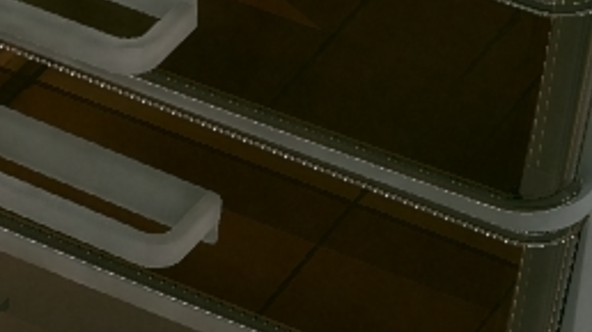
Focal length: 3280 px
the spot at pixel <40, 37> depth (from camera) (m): 0.997
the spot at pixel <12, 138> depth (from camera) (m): 1.086
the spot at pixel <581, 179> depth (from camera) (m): 1.010
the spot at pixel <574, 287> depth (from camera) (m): 1.040
